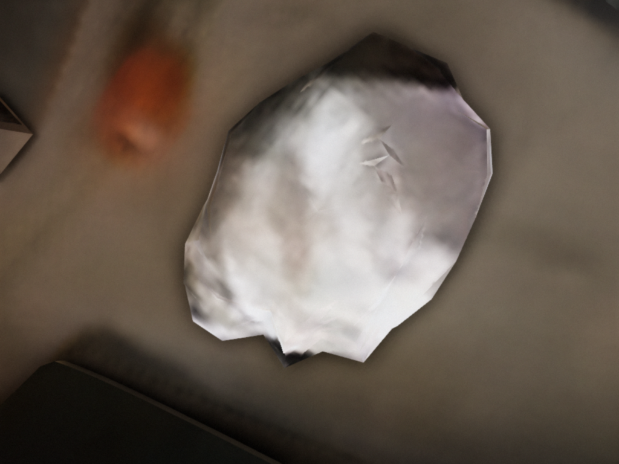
From where the camera sits, does pixel [343, 212] lie nearer than pixel [253, 409]?
Answer:
Yes.
Quick one: depth of pixel [486, 53]?
Answer:
0.155 metres.
What's the distance from my viewpoint to pixel [48, 81]?
Answer:
0.182 metres.
